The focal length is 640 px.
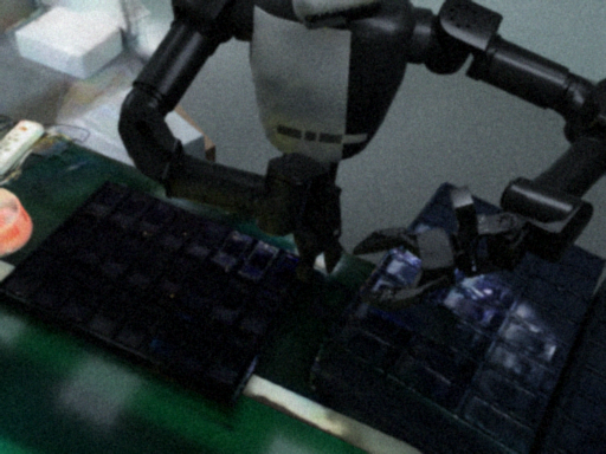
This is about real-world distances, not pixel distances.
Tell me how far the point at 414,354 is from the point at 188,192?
493mm

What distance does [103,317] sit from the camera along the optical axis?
1282 mm

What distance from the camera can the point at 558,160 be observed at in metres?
1.082

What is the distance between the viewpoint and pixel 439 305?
1.236m

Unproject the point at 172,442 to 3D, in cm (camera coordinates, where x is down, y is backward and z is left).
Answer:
(39.0, -115.3, 23.6)

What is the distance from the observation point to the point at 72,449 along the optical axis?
1.126 metres

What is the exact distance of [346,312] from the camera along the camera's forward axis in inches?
47.25

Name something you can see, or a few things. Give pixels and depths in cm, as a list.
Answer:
- black tray grid [175, 317]: 130.4 cm

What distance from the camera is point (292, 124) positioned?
1270mm

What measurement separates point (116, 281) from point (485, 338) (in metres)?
0.754

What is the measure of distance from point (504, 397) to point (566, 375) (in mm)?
198

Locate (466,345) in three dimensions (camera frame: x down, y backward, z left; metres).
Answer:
(0.220, -1.184, -0.304)

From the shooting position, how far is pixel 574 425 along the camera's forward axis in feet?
3.710

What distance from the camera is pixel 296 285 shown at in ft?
4.546

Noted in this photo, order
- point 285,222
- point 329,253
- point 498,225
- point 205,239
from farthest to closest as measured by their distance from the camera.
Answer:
point 205,239 > point 329,253 > point 285,222 > point 498,225

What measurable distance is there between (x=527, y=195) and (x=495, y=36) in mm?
342

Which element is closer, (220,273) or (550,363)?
(550,363)
